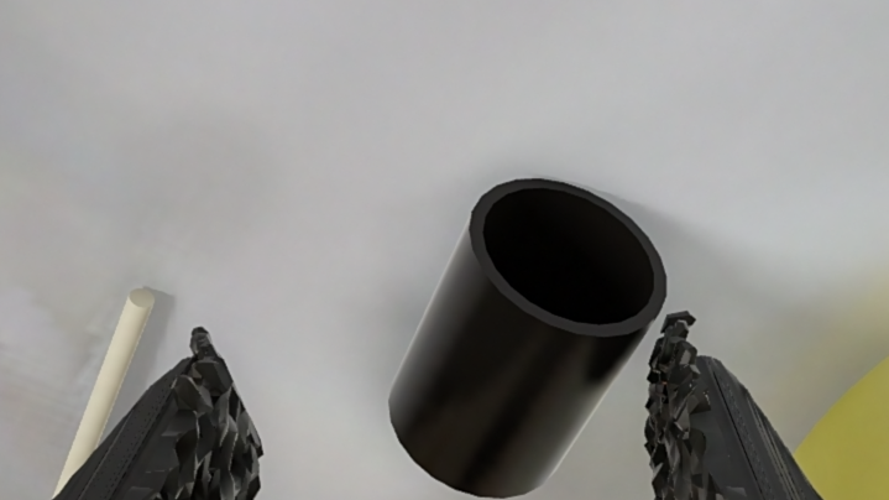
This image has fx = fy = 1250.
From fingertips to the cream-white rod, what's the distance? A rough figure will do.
3 centimetres
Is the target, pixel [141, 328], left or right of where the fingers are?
left
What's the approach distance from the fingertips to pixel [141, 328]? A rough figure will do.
1 centimetre
